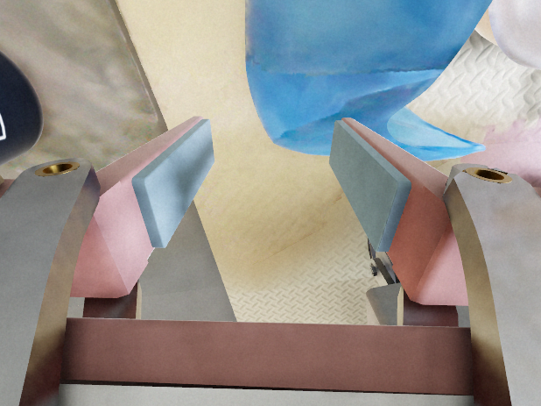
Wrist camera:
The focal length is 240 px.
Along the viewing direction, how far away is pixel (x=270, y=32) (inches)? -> 10.8
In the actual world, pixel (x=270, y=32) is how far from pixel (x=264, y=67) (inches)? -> 1.5
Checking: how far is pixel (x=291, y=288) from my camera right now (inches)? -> 23.9
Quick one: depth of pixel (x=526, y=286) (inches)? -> 0.8
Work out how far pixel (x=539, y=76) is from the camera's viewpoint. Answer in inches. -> 14.9
